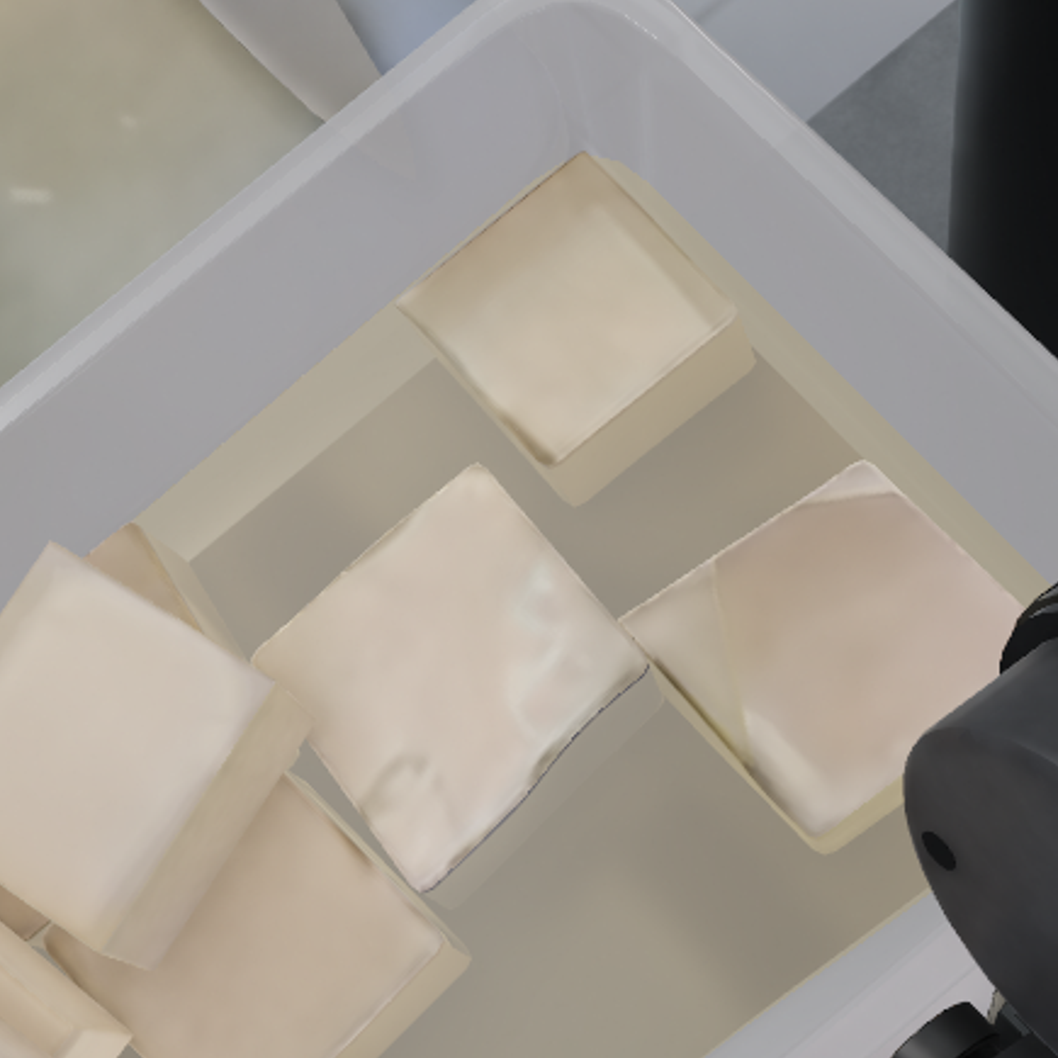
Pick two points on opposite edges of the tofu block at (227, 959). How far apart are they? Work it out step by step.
Physical span ≈ 7.2 cm
Endpoints: (134, 1048), (352, 841)
Span in pixels = √((352 − 134)² + (1048 − 841)²) = 301 px
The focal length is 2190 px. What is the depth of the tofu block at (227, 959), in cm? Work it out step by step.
Distance from the camera = focal length × physical span / span in pixels = 2190 × 7.2 / 301 = 52.4 cm
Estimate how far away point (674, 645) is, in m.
0.533
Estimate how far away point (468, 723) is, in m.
0.538
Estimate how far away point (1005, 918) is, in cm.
25.8
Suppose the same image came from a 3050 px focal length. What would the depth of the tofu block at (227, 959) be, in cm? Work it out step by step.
Distance from the camera = focal length × physical span / span in pixels = 3050 × 7.2 / 301 = 73.0 cm
